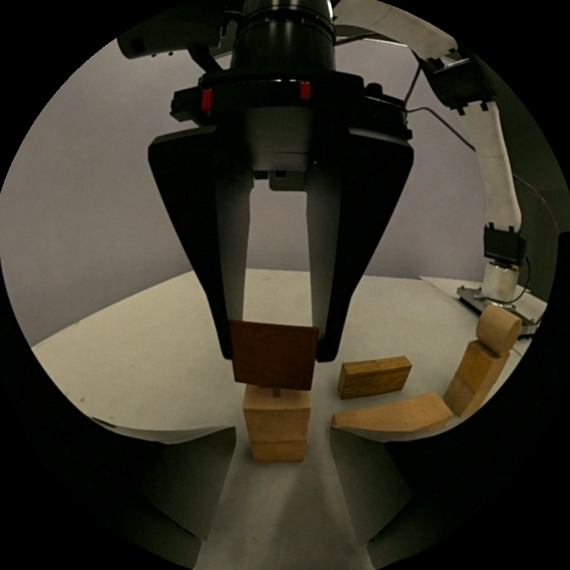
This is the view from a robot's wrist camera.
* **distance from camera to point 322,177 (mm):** 67
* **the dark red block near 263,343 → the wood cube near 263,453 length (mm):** 80
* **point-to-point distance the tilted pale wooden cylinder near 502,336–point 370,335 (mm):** 174
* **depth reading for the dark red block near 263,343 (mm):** 64
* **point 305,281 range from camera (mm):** 482
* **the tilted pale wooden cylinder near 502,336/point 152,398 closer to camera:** tilted pale wooden cylinder near 502,336
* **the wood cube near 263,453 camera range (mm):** 89
